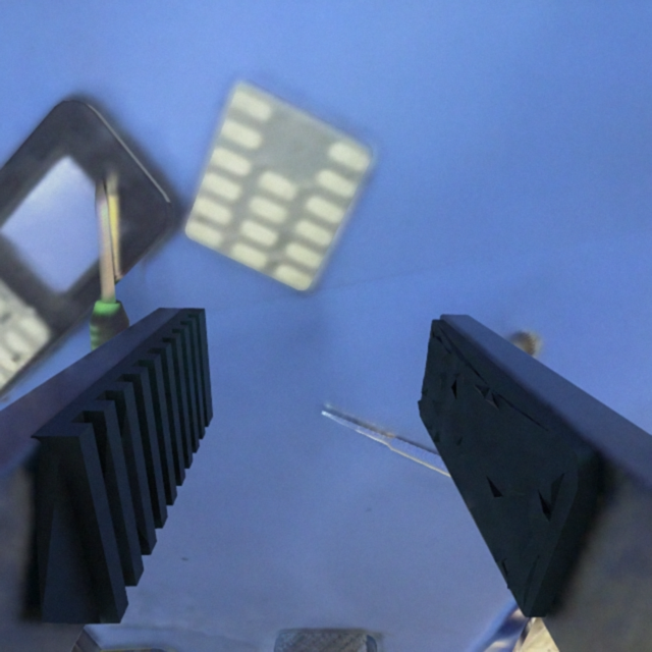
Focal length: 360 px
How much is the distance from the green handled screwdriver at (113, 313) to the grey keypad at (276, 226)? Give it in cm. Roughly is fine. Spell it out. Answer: six centimetres
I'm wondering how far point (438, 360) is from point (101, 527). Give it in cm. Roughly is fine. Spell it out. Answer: five centimetres
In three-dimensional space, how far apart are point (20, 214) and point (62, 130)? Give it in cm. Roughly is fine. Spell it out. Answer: three centimetres
